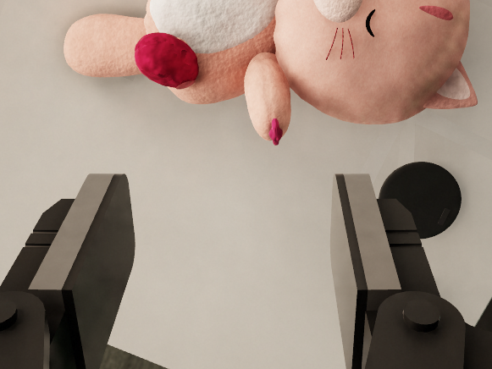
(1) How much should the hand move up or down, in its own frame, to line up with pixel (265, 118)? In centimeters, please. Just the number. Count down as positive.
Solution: 7.9
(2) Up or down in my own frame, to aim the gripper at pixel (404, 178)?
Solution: down
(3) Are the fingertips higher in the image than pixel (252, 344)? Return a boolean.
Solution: true
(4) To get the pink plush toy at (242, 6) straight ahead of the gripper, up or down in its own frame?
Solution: down
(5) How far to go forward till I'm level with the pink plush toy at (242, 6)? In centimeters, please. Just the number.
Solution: 24.5
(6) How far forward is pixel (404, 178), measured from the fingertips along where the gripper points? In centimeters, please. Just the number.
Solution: 29.1
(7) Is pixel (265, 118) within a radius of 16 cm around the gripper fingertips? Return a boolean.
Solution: false
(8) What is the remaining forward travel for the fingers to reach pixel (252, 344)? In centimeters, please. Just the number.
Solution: 27.0
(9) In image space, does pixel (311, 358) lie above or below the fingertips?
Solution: below
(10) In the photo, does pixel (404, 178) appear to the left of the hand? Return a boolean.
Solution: false
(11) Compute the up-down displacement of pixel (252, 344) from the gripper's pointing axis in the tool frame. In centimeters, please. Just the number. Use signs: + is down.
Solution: 29.8
